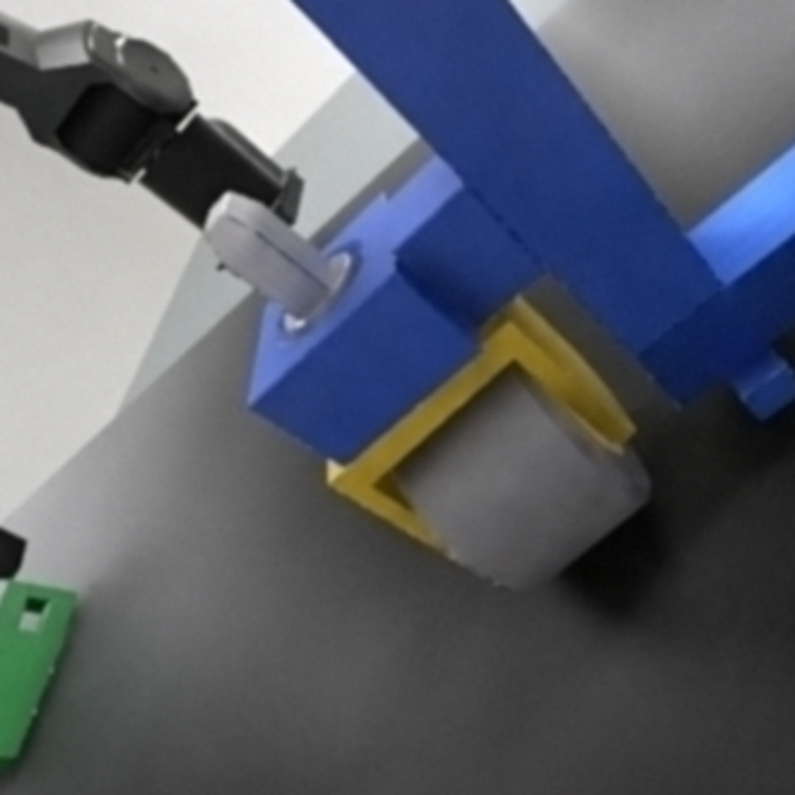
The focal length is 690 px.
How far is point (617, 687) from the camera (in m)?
0.10
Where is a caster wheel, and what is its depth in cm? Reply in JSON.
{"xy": [540, 475], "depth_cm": 9.4}
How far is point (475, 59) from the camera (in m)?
0.07
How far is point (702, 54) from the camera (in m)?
0.19
